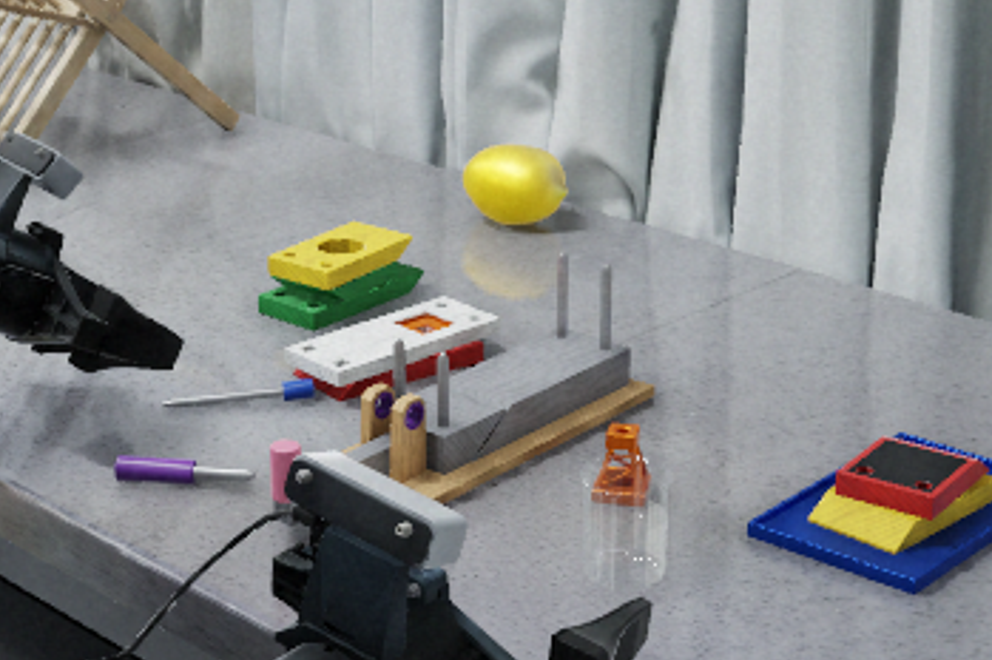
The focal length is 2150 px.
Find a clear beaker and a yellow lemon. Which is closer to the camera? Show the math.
Clear beaker: pixel (629, 541), depth ~ 112.0 cm
Yellow lemon: pixel (524, 183), depth ~ 165.8 cm
Depths: 112.0 < 165.8
Closer to the camera: clear beaker
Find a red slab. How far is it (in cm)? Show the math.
Location: (862, 479)
Endpoints: (850, 463), (962, 491)
Apparent size = sqrt((962 - 850)**2 + (491 - 463)**2) = 115 px
Actual size ~ 6.1 cm
Depth = focal length * actual size / apparent size = 2150 * 6.1 / 115 = 114.0 cm
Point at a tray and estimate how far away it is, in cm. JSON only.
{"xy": [851, 556], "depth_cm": 114.3}
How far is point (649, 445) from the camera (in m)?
1.306
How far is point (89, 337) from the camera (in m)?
1.275
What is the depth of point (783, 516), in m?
1.200
